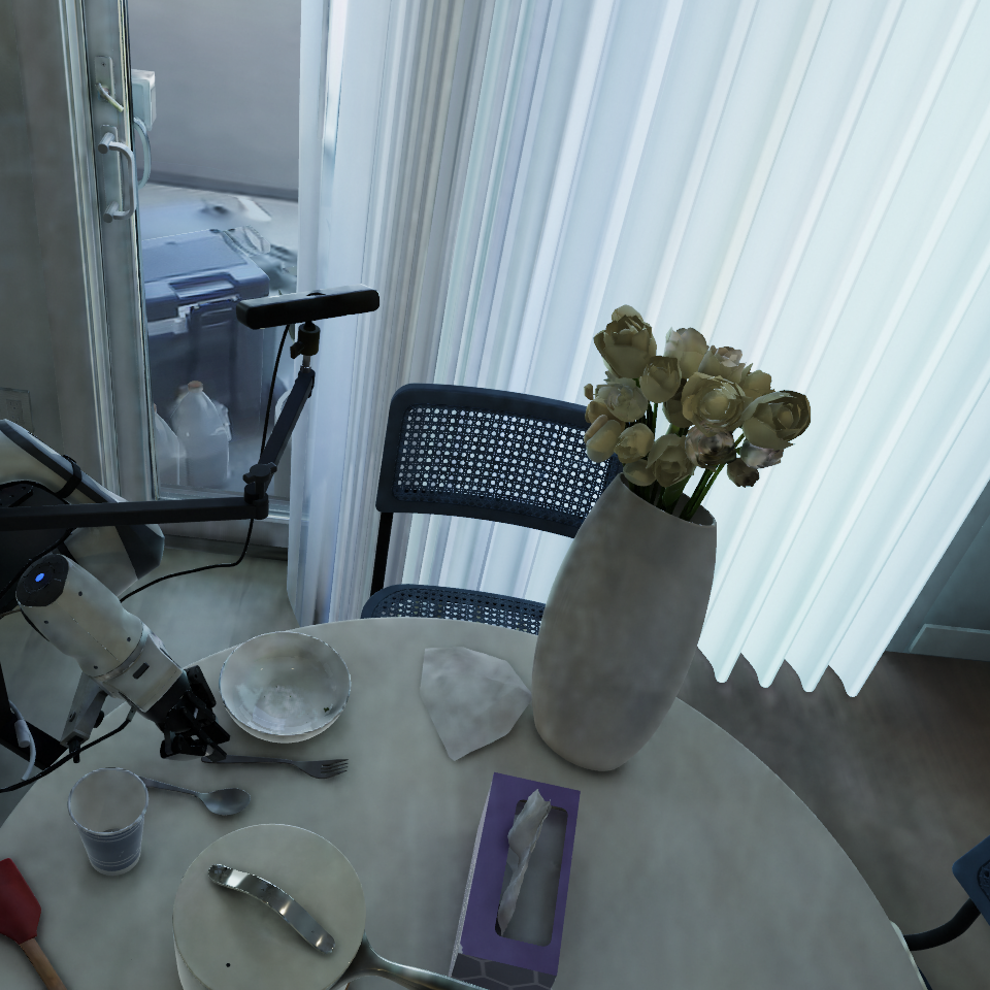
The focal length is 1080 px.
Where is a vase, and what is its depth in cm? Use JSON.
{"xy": [597, 668], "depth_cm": 131.3}
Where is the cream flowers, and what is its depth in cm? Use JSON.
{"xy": [738, 391], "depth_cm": 109.1}
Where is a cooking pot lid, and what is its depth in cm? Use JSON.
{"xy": [311, 918], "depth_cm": 111.8}
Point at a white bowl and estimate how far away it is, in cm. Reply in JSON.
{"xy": [303, 677], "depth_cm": 151.7}
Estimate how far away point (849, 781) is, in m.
2.451
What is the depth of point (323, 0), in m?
1.711
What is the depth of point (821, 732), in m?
2.549
